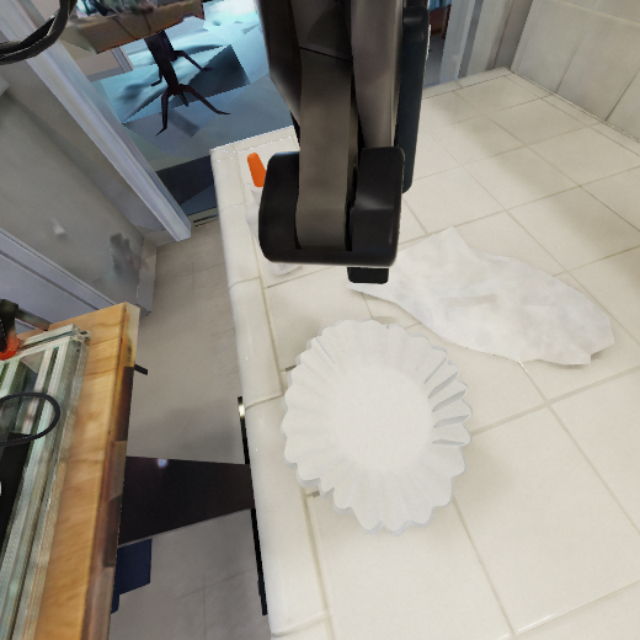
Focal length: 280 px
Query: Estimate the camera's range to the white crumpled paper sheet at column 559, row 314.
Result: 26.0 cm
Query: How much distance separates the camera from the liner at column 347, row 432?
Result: 25.0 cm
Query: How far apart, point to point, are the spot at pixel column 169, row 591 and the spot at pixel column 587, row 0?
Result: 172.9 cm
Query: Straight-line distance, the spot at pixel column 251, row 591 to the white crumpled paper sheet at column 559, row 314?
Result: 118.9 cm
